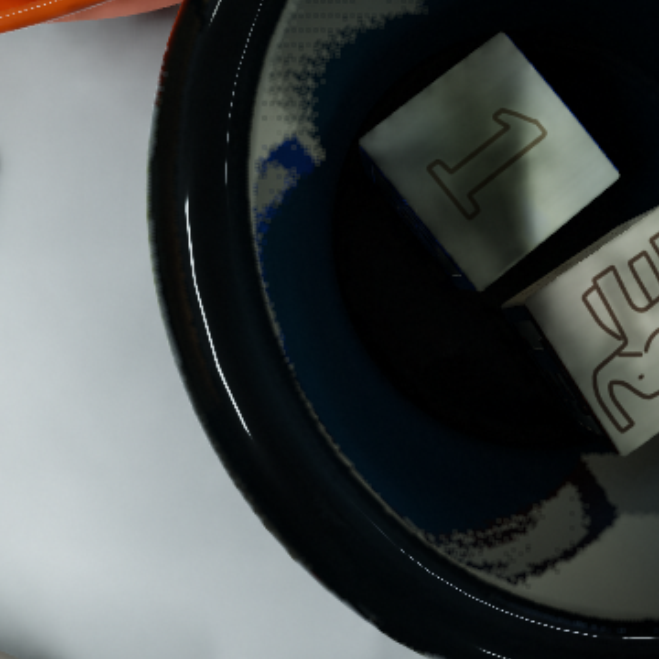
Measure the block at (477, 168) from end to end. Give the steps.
Real size ≈ 3.3 cm
Edge pixels: (408, 225), (562, 100)
Size in the image = √((562 − 408)² + (225 − 100)²) = 198 px
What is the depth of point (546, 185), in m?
0.107
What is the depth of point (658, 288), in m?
0.107
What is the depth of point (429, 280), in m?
0.137
